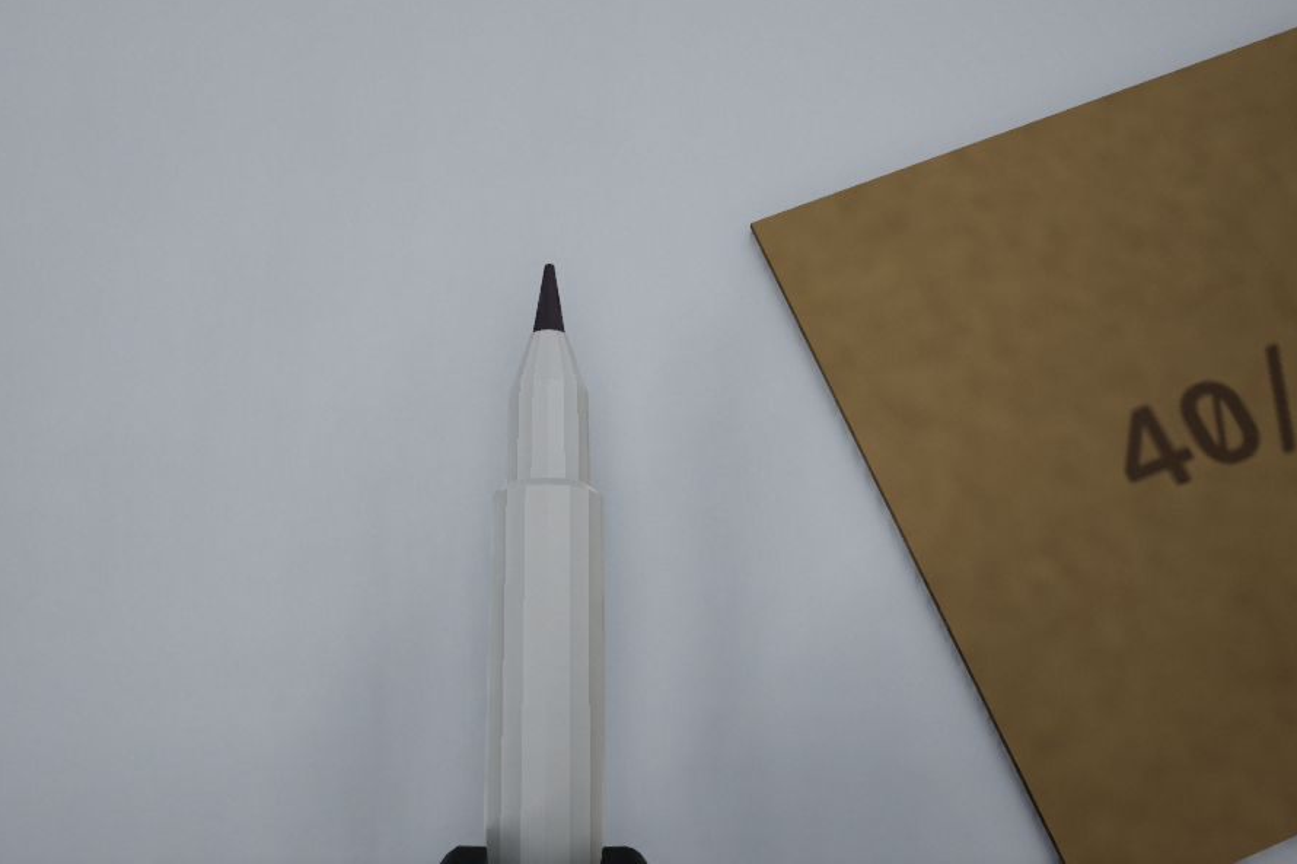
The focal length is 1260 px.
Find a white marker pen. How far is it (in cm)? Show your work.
Position in the image: (550, 418)
Edge pixels: (490, 563), (604, 563)
Size in the image = 604 − 490 = 114 px
Real size ≈ 1.1 cm
Distance from the camera = focal length × real size ÷ size in the image = 1260 × 1.1 ÷ 114 = 12.2 cm
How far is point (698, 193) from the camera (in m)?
0.174
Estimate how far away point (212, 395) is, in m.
0.165
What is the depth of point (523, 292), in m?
0.169
